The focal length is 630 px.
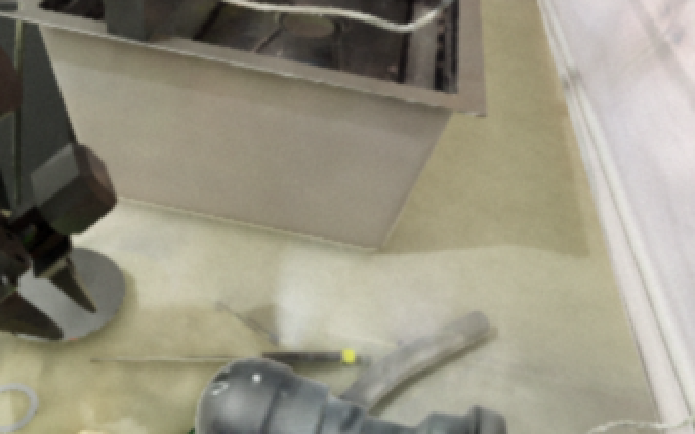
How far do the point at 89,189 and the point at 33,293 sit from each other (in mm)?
233

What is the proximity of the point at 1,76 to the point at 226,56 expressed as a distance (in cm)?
22.1

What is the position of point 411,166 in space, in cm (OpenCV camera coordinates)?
(5.7, -4.5, 58.6)

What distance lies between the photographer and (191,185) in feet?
2.100

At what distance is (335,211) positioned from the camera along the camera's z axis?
0.639 metres

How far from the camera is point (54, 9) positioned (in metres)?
0.557

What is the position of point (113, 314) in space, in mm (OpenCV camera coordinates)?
(-207, 86, 544)

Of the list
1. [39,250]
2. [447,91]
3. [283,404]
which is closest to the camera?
[39,250]

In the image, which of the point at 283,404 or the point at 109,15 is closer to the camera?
the point at 283,404

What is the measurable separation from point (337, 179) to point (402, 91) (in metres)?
0.121

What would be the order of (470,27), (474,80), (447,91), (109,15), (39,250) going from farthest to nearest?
(470,27) > (447,91) > (474,80) > (109,15) > (39,250)

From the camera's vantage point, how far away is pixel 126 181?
649mm

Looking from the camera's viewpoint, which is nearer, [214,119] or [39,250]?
[39,250]

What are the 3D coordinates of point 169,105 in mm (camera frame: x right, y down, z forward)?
(-162, -101, 572)

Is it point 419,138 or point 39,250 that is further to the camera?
point 419,138

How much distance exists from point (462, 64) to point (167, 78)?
25.8 centimetres

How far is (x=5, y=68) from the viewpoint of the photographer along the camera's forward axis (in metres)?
0.325

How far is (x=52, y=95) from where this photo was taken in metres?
1.079

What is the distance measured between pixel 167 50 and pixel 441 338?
34.3 cm

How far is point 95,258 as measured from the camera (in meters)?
0.587

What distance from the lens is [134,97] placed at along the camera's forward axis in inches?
22.48

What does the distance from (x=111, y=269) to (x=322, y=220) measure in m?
0.213

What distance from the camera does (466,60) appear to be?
580 millimetres
